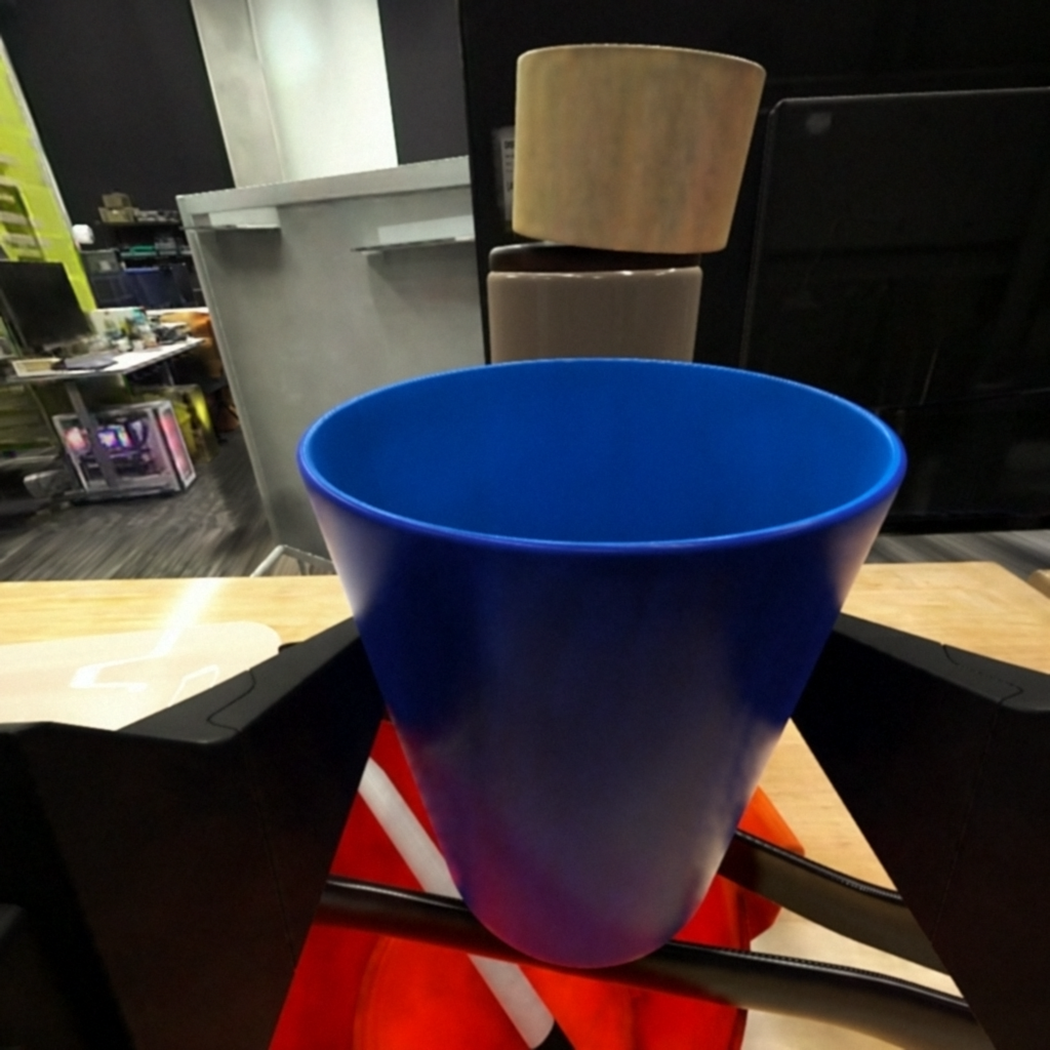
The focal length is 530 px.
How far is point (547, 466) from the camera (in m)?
0.123
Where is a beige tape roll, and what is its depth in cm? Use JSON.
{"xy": [617, 122], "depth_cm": 12.3}
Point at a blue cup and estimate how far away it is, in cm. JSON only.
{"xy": [714, 522], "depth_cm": 11.2}
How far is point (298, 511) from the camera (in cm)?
187.6
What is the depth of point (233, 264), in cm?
152.1
